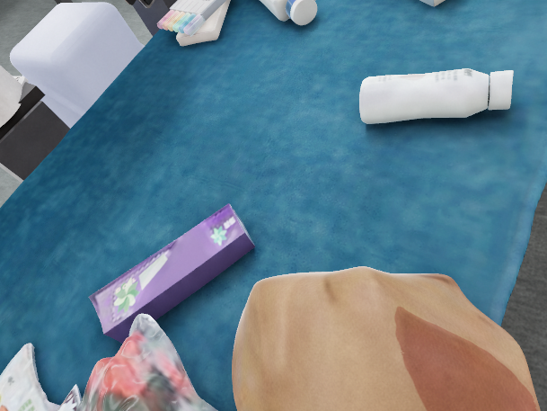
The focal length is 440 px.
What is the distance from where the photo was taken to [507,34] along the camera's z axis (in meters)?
0.55

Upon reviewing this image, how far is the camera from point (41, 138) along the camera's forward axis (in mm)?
878

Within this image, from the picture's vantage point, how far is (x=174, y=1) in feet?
3.33

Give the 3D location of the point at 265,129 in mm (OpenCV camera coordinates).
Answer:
(-11, -106, 601)

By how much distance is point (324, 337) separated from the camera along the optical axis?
1.017ft

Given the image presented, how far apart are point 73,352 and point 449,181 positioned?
18.15 inches

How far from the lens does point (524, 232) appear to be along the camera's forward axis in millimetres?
413

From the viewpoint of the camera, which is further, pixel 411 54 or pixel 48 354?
pixel 411 54

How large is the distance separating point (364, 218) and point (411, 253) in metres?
0.06

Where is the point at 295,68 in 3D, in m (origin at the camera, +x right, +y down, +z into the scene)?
(0.034, -0.205, 0.649)

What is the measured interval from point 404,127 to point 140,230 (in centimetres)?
35.9

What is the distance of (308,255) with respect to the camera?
0.47 metres

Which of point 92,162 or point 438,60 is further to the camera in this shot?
point 92,162

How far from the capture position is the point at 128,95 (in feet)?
2.49

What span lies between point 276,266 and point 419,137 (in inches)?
8.81

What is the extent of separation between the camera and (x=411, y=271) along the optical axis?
16.87 inches

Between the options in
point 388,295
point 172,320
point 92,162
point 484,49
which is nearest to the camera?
point 388,295
